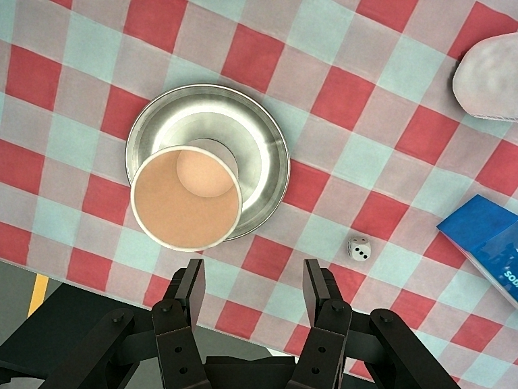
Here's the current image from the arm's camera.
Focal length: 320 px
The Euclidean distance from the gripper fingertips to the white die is 14.8 centimetres.
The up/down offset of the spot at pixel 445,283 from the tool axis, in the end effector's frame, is 9.0 centimetres down.
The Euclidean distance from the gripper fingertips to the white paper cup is 10.0 centimetres.
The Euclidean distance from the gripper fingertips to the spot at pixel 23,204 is 25.2 centimetres.
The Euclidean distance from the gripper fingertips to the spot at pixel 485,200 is 22.8 centimetres.
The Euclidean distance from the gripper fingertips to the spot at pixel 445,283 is 24.4 centimetres.
